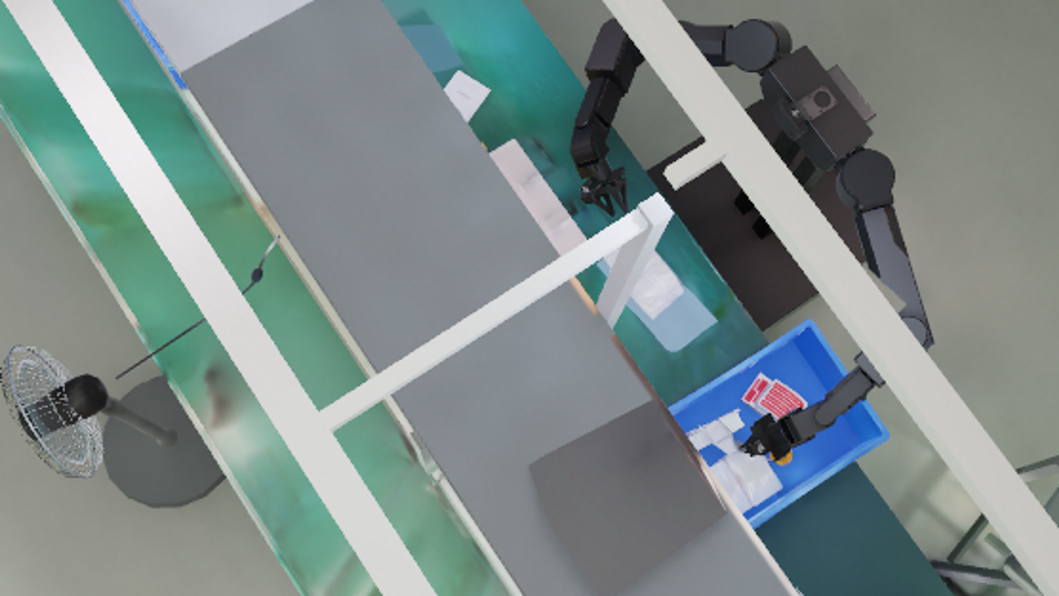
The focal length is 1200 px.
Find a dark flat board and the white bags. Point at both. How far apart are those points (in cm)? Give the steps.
Dark flat board: at (627, 488), depth ≈ 233.9 cm
White bags: at (762, 486), depth ≈ 286.1 cm
Difference in the image plane ≈ 34.3 cm
Depth difference = 286.1 - 233.9 = 52.2 cm
Total distance = √(difference in the image plane² + depth difference²) = √(34.3² + 52.2²) = 62.5 cm
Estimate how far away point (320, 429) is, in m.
1.712
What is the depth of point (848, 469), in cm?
300.0
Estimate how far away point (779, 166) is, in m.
1.749
